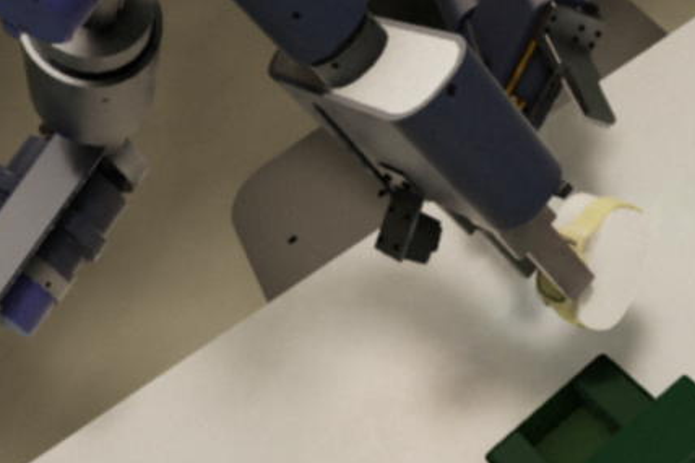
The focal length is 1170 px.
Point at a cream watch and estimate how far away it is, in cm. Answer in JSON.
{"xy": [603, 208], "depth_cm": 64.6}
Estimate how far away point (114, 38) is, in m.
0.56
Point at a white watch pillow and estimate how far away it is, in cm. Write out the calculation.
Pixel: (625, 263)
Edge pixels: (593, 329), (627, 208)
Apparent size = sqrt((627 - 593)^2 + (329 - 208)^2) = 126 px
Actual size ≈ 7.0 cm
Distance from the camera = focal length * actual size / apparent size = 1170 * 7.0 / 126 = 65.0 cm
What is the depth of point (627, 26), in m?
1.42
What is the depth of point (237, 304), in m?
2.03
